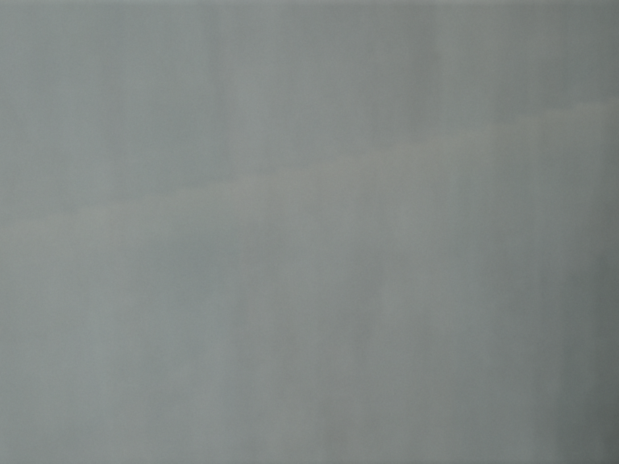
Has pixel [381, 267] got more than 70 cm of space between it and the camera? Yes or no?
No.

Roughly how much farther back than pixel [211, 60] is pixel [537, 299]? Answer in cm. Round it. Leave out the unit.
5

distance camera pixel [75, 329]
Answer in cm. Round it. Leave out the unit.
31

Range to pixel [45, 400]? Answer in cm. Round it. Leave out the unit.
32

How far is pixel [495, 351] located from pixel [75, 329]? Answer in cm. Round it. Leave out the unit.
8

camera to pixel [495, 351] distance pls
Answer in cm. Round it. Leave out the unit.
35

How far does pixel [257, 261] lie from the point of view of this shot? Answer in cm. Round it. Leave out the unit.
32

How far is pixel [257, 261] from pixel [537, 299]? Answer in cm. Round it. Leave out the unit.
5

